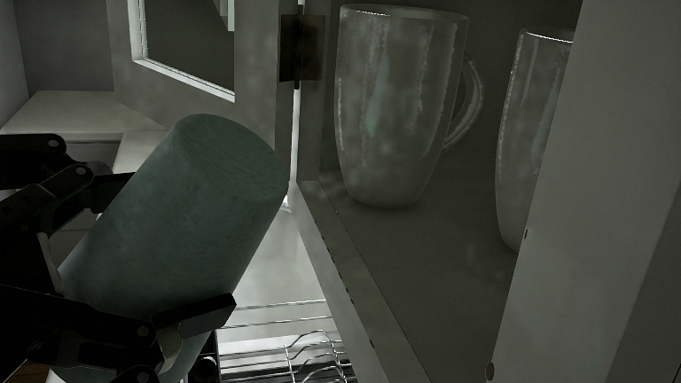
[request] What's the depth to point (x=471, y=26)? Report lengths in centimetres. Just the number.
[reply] 46.1
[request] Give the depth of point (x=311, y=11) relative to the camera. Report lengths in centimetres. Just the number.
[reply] 40.1
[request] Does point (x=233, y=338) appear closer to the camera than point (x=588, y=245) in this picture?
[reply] no
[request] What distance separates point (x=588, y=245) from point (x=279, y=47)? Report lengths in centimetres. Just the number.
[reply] 31.9
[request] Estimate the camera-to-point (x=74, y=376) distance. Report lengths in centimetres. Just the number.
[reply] 24.6
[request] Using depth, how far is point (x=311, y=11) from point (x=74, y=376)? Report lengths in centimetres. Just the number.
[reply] 29.0
